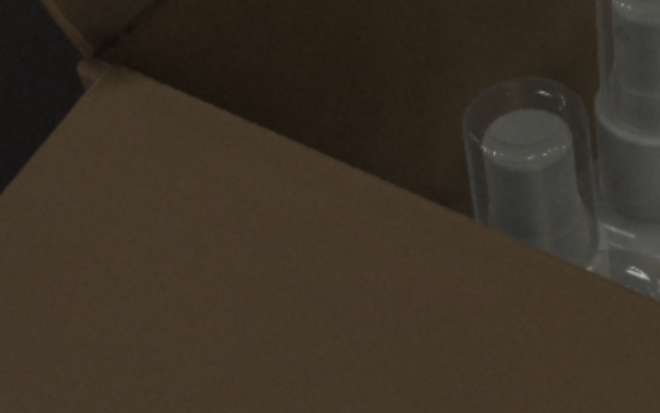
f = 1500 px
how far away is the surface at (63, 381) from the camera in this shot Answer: about 15.9 cm
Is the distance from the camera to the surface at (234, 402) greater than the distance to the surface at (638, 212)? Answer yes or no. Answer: no
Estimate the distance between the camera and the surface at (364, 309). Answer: about 15.3 cm
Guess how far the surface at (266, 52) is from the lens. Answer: about 21.2 cm
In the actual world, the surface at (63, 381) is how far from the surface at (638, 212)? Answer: about 14.4 cm
